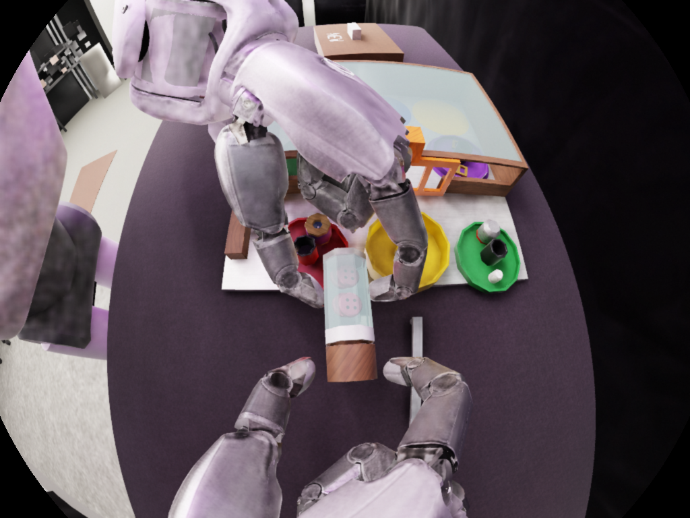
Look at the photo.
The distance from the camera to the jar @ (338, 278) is 16 centimeters.
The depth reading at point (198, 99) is 13 centimeters.
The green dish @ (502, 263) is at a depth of 23 centimeters.
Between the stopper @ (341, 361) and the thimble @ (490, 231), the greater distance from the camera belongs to the thimble.
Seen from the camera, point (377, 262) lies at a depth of 23 centimeters.
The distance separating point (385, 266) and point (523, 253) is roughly 17 centimeters.
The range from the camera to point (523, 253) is 25 centimeters.
